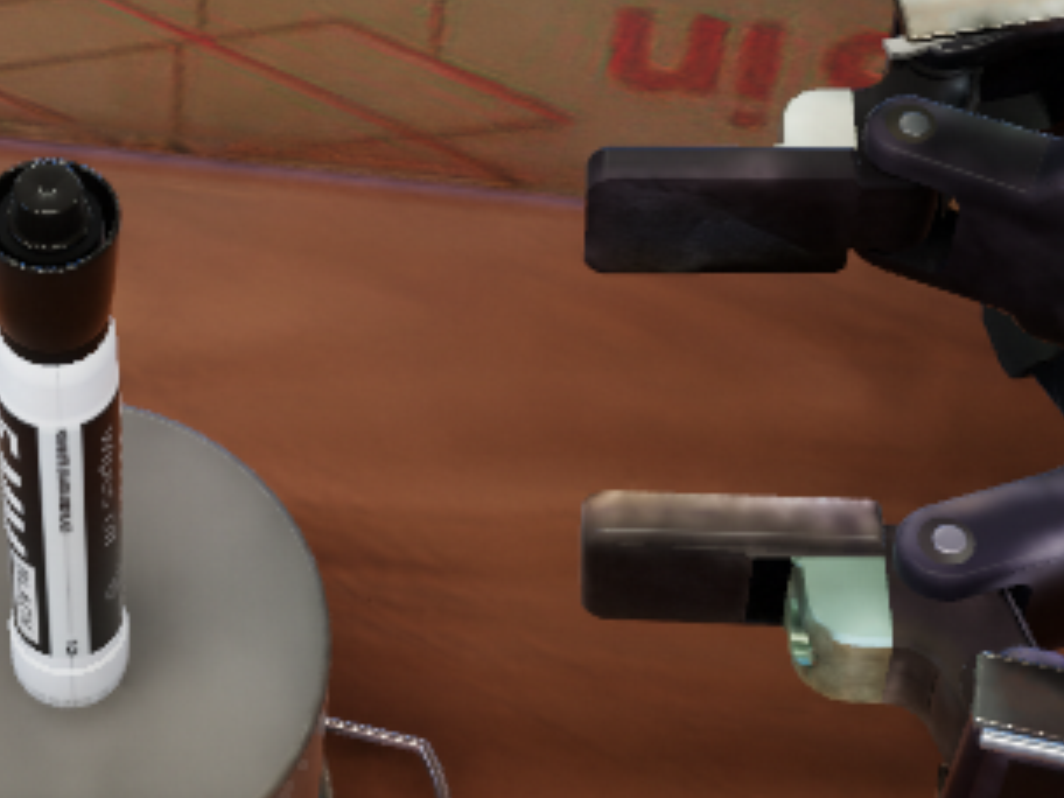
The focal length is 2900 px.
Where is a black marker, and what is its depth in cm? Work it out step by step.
Position in the image: (78, 407)
Edges: (3, 520), (122, 513)
Size in pixels = √((122 − 3)² + (520 − 513)²) = 119 px
True size ≈ 1.7 cm
Depth = focal length × true size ÷ size in pixels = 2900 × 1.7 ÷ 119 = 41.4 cm
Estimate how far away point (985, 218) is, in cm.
39.9
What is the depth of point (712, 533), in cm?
36.7
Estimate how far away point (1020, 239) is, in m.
0.399
